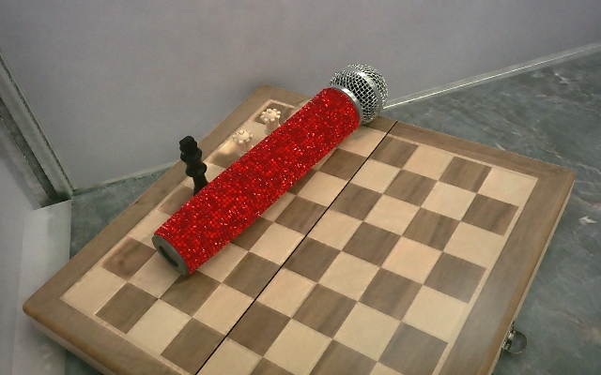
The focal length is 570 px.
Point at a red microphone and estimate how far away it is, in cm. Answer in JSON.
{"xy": [232, 216], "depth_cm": 38.9}
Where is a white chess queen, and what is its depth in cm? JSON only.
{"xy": [270, 116], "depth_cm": 44.3}
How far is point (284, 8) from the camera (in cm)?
51.3
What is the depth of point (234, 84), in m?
0.548
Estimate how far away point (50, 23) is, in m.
0.461
